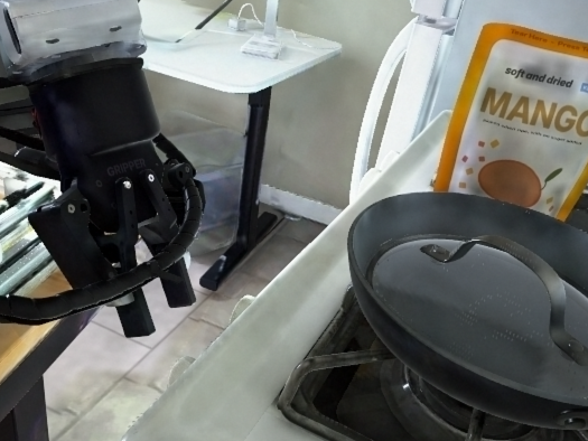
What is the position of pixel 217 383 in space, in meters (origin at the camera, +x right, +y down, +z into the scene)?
(-0.044, 0.095, 0.332)

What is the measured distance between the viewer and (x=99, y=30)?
30.3 cm

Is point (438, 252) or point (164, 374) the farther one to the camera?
point (164, 374)

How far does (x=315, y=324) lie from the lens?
0.402m

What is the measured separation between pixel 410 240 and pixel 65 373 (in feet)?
4.394

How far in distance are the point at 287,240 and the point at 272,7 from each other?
868mm

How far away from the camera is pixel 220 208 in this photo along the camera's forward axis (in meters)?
2.021

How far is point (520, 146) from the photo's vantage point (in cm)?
48.7

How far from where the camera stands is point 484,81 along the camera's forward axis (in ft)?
1.579

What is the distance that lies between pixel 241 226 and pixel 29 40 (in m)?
1.763

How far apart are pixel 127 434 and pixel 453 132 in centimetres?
36.5

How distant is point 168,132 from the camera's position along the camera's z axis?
214.2 cm

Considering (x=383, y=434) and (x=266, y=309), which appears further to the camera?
(x=266, y=309)

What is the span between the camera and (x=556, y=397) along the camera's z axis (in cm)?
25.2

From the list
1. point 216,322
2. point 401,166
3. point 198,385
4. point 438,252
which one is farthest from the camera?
point 216,322

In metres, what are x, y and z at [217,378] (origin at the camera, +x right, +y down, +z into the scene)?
(-0.045, 0.093, 0.333)

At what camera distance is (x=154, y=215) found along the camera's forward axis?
15.85 inches
